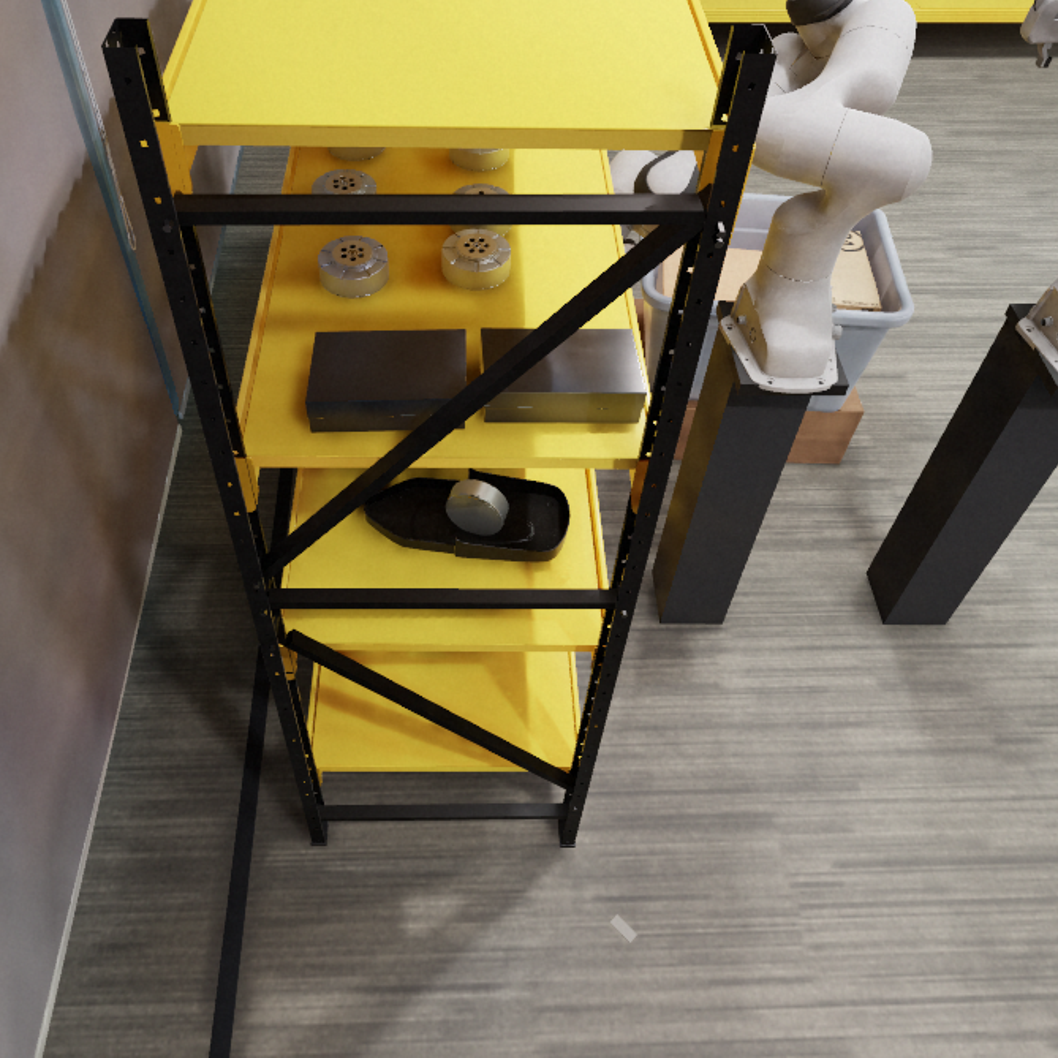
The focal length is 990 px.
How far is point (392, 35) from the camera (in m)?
0.917
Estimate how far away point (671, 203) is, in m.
0.838
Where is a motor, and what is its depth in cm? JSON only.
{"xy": [486, 505], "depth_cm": 149.5}
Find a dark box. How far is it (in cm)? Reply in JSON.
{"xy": [421, 364], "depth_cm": 114.9}
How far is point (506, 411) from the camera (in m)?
1.145
